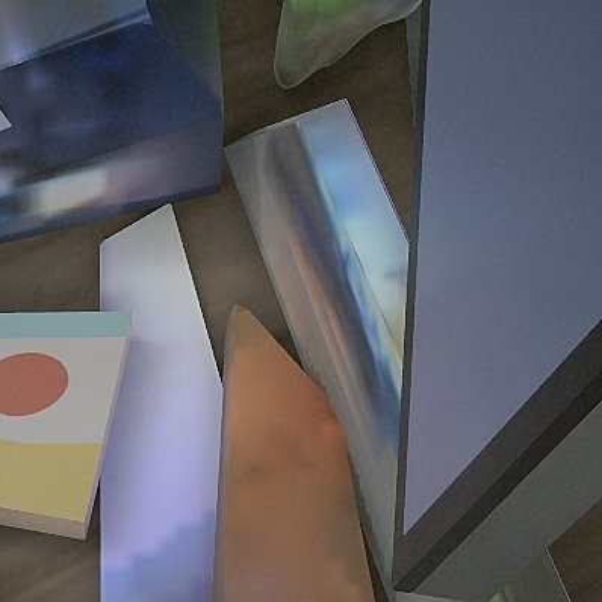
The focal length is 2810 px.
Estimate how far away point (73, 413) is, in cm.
80.8
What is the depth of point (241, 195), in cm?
85.7
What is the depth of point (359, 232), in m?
0.74
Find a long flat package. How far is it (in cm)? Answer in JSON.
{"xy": [170, 360], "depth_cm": 83.5}
